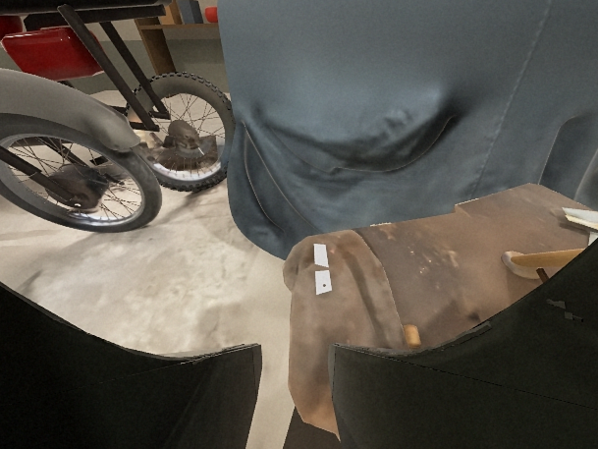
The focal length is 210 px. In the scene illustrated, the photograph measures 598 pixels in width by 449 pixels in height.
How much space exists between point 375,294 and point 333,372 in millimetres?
176

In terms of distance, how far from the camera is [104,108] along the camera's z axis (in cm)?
62.7

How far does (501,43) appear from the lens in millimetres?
347

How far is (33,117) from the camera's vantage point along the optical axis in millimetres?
615

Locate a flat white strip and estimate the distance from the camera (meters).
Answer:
(319, 275), 0.245 meters

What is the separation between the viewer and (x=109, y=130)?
0.65m

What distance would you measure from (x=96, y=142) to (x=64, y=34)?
19.85 inches

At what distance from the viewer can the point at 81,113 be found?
610 millimetres

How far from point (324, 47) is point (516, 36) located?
30.9cm

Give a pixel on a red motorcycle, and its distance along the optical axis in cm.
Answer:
(77, 52), 82.8 cm

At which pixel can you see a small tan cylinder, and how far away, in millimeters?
[408,329], 205 millimeters

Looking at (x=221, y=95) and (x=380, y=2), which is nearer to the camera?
(x=380, y=2)

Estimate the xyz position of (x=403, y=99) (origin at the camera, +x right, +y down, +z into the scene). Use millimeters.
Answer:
(196, -232, 396)

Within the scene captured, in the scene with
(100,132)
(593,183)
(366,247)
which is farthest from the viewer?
(100,132)

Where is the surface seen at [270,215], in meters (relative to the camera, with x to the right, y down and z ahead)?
(-0.101, -0.030, 0.764)

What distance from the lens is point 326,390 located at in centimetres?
17.6

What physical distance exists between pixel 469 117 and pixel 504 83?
0.07 m

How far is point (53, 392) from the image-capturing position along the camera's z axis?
16mm

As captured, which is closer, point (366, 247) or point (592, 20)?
point (366, 247)

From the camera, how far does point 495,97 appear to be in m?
0.39
